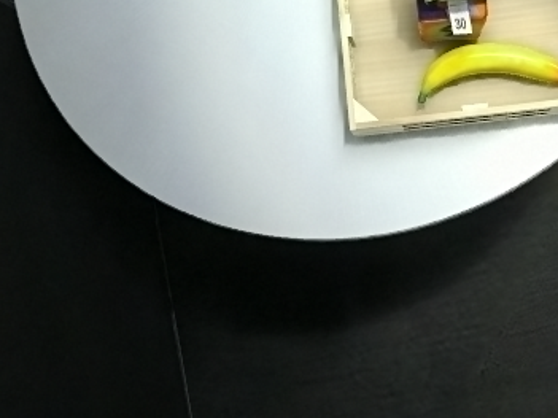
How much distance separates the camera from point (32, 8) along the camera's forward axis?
100.8 centimetres

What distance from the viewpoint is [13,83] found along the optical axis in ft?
3.977

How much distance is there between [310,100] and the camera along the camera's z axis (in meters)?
0.895

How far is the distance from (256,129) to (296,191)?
102 millimetres

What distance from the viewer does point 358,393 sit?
1.587 m

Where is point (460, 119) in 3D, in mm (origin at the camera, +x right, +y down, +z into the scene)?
(223, -111, 816)

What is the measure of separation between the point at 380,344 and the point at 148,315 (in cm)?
53.0

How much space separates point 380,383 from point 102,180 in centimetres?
77.0

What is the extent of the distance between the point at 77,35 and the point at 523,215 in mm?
1046

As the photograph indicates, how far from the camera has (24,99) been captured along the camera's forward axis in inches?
48.75

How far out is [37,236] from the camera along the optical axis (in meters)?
1.197

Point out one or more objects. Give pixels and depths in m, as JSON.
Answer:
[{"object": "yellow banana", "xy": [544, 70], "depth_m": 0.793}]

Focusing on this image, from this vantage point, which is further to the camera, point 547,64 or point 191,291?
point 191,291

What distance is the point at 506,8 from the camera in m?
0.836

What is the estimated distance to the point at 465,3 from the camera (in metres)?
0.743

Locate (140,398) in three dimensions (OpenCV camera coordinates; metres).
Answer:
(-0.284, 0.382, 1.452)
